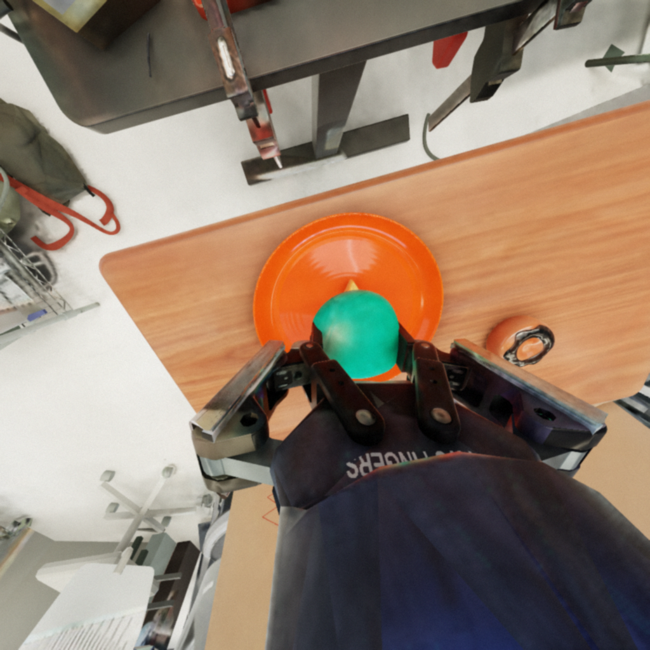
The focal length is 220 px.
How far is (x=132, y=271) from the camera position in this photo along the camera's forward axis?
8.18 inches

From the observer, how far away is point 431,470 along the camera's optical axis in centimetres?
3.7

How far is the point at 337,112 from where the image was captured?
46.5 cm

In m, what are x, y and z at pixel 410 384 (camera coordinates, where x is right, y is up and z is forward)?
(0.037, -0.026, 0.097)

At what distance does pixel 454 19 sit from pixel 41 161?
1.18 m

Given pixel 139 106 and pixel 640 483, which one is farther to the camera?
pixel 640 483

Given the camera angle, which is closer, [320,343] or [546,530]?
[546,530]

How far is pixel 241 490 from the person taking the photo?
36.1 centimetres

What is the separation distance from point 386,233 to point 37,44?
319mm

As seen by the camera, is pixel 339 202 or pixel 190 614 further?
pixel 190 614

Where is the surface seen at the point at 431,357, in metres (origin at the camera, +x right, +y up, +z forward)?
(0.053, -0.016, 0.111)

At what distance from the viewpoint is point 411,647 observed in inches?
0.92

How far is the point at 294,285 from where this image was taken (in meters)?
0.22

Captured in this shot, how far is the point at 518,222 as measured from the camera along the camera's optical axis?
0.680ft

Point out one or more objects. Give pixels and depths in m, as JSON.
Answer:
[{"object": "green ball toy", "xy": [357, 344], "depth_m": 0.132}, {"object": "rucksack", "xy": [46, 178], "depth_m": 0.732}]

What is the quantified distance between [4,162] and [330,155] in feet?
3.34

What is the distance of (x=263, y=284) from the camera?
0.20 m

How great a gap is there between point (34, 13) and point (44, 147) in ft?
3.01
